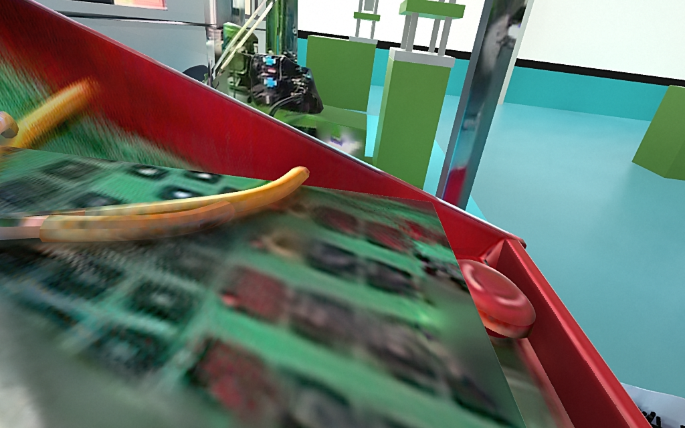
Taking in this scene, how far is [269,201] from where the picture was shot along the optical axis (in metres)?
0.143

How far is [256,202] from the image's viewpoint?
13.7 centimetres

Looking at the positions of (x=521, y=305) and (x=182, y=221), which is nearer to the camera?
(x=182, y=221)

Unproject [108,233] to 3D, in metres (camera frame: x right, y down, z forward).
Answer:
(-0.069, 0.006, 0.107)

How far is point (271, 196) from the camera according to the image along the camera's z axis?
0.142 m

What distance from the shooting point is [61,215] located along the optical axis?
108mm

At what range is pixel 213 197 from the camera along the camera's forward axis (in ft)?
0.420

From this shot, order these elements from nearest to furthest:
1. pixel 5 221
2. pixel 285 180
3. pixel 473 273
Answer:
1. pixel 5 221
2. pixel 285 180
3. pixel 473 273

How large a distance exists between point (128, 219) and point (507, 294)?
6.11 inches

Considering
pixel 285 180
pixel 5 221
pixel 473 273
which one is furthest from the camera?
pixel 473 273

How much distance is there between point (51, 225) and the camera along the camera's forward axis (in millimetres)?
104

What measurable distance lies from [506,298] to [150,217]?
0.485 feet

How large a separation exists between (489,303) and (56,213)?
0.536 ft

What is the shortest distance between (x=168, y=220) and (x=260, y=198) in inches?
1.36

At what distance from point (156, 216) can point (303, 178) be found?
0.065 meters

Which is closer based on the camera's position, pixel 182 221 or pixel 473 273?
pixel 182 221

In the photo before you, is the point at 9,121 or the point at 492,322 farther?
the point at 9,121

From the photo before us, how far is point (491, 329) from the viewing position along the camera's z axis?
161 mm

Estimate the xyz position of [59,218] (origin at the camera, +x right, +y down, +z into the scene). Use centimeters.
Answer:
(-8.1, 0.1, 10.5)

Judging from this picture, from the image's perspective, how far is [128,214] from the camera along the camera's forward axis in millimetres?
115

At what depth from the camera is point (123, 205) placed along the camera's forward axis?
0.116 meters

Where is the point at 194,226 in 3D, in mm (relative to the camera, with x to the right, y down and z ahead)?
(-47, 4, 117)
